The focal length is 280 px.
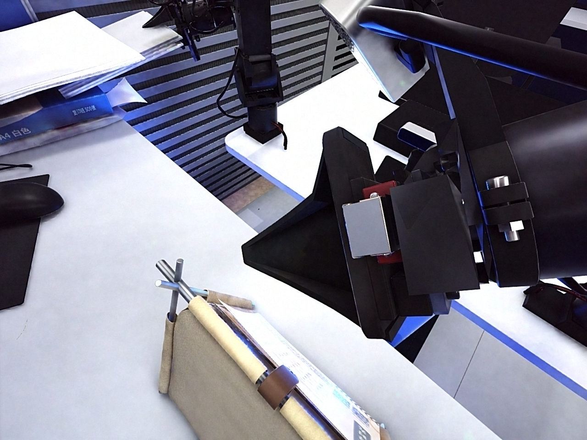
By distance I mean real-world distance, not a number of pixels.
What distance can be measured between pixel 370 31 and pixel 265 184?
1476 millimetres

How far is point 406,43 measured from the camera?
106 millimetres

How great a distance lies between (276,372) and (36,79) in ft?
1.99

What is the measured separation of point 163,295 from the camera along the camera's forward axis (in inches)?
13.91

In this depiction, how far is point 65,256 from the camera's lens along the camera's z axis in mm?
378

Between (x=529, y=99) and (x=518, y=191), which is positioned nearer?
(x=518, y=191)

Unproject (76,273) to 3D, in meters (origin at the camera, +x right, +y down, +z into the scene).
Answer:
(-0.286, 0.071, 0.363)

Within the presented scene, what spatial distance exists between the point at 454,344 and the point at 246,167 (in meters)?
1.22

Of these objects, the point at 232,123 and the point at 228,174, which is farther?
the point at 228,174

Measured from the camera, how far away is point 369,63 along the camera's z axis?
11.7 cm

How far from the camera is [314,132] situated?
614mm

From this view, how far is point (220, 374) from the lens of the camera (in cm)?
19.9

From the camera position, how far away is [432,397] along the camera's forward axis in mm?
302

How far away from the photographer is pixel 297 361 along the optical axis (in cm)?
26.7

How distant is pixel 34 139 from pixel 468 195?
702mm

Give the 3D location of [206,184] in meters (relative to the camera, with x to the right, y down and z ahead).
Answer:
(-0.410, -0.165, 1.295)

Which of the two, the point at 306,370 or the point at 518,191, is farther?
the point at 306,370
